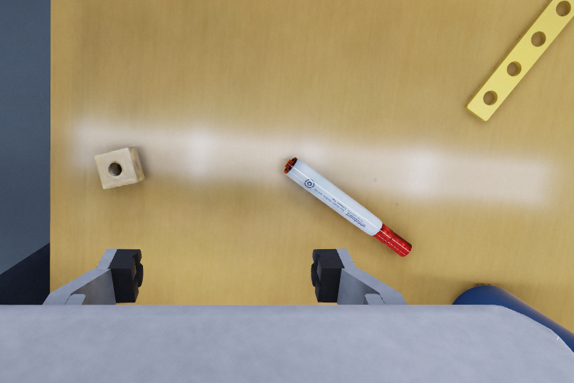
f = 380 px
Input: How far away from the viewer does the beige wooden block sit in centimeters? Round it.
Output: Roughly 32 cm from the viewpoint.
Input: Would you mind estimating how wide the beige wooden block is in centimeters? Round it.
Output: It's about 4 cm across.
